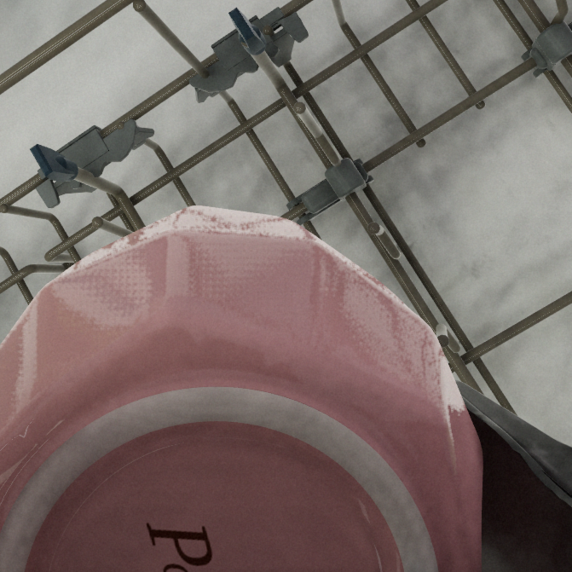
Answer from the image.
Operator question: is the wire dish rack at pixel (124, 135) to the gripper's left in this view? yes
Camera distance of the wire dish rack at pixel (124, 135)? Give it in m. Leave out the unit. 0.306
